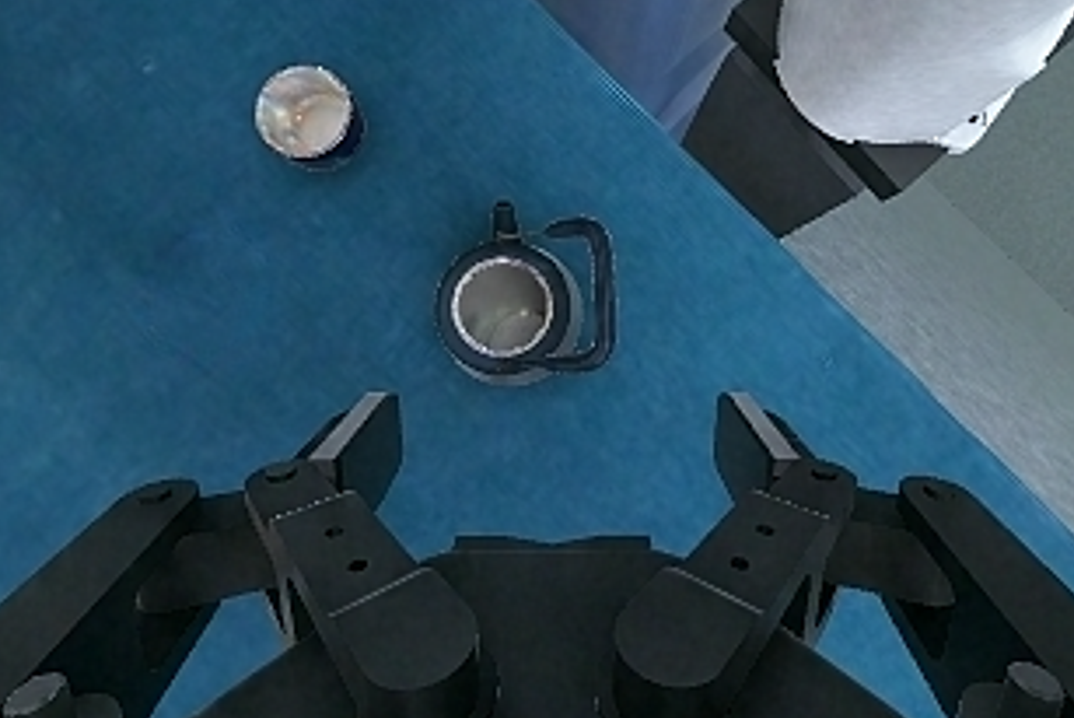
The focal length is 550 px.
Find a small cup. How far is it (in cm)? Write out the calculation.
Position in the image: (299, 124)
Edges: (276, 153), (346, 84)
Size in pixels = sqrt((346 - 276)**2 + (153 - 84)**2) = 98 px
Physical size ~ 6.2 cm
Distance = focal length * physical size / size in pixels = 550 * 6.2 / 98 = 34.8 cm
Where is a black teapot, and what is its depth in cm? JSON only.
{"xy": [530, 330], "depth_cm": 37.3}
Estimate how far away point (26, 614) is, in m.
0.069
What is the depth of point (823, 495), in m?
0.096
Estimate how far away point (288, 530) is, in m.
0.078
